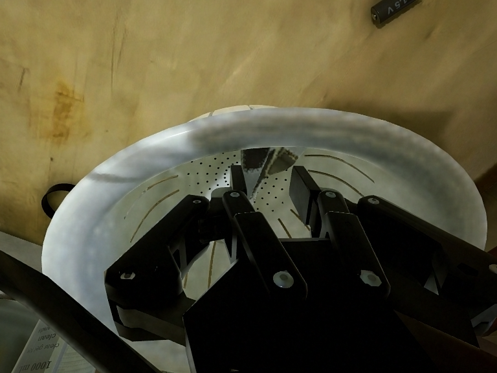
Operator: What's the fingertip-to-target distance if the target is the black band near column 44, row 205 (cm)? Format: JSON
Robot: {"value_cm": 27.3}
Operator: How far is the spot at column 158, row 179 displaced sideways from the gripper fingers (cm)? Format: JSON Use signs: + is right.
Robot: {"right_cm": -8.9}
Operator: right of the claw: the spot at column 354, row 164? Format: JSON
Robot: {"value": true}
